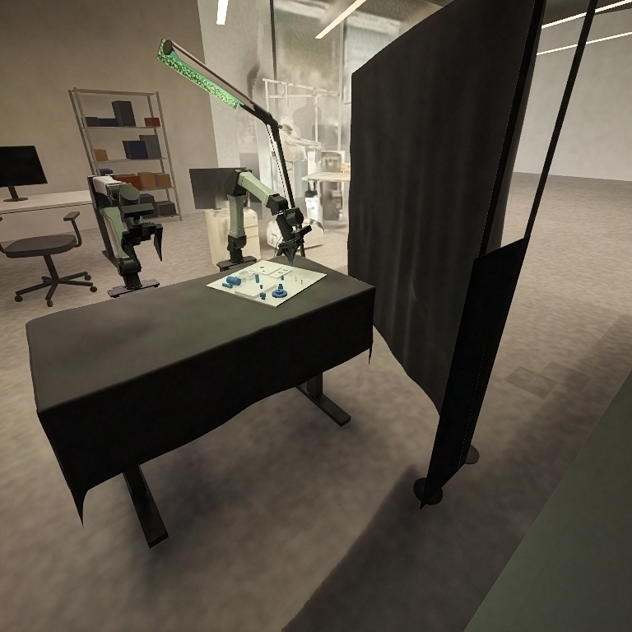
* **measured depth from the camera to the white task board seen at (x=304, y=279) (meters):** 1.57
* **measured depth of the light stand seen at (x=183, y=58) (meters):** 1.09
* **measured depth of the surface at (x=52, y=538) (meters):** 1.31
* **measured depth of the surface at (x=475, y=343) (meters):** 1.12
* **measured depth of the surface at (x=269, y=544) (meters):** 1.29
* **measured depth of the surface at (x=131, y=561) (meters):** 1.24
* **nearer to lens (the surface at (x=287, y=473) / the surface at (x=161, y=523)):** surface at (x=161, y=523)
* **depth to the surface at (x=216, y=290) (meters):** 1.48
